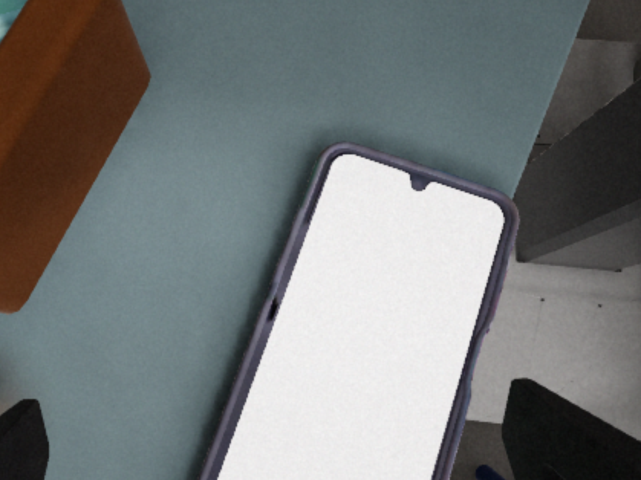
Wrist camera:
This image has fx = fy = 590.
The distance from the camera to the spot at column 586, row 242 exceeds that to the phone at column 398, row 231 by 0.412 meters.
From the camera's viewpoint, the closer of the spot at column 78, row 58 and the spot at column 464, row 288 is the spot at column 78, row 58.
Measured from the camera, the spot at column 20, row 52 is 0.165 meters away.
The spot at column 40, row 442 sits 0.106 meters from the camera.
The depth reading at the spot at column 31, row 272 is 0.212 meters.
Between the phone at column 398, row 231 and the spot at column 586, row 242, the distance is 0.473 meters.
